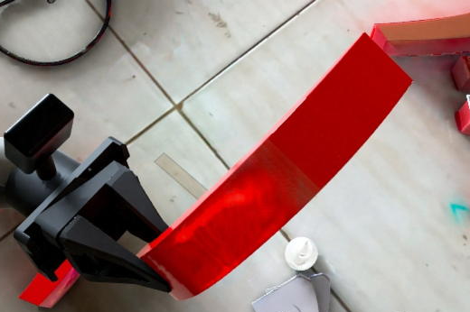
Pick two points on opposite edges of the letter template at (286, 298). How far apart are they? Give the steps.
Real span ≈ 6.1 cm
Edge pixels: (258, 298), (317, 298)
Span in pixels = 317 - 258 = 59 px
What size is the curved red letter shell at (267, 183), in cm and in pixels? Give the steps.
Real span ≈ 20.1 cm
Edge pixels: (168, 281), (393, 60)
Span in pixels = sqrt((393 - 168)^2 + (281 - 60)^2) = 315 px
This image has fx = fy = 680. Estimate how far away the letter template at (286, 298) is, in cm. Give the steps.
Depth = focal length * real span / span in pixels = 680 * 6.1 / 59 = 70.3 cm
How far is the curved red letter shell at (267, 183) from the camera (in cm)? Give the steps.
Depth = focal length * real span / span in pixels = 680 * 20.1 / 315 = 43.4 cm
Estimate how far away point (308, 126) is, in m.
0.39
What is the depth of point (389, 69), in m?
0.41
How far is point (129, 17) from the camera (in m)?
0.80
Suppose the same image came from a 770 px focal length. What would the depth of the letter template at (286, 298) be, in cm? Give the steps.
Depth = focal length * real span / span in pixels = 770 * 6.1 / 59 = 79.6 cm
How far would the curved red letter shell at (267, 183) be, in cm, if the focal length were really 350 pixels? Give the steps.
Depth = focal length * real span / span in pixels = 350 * 20.1 / 315 = 22.3 cm
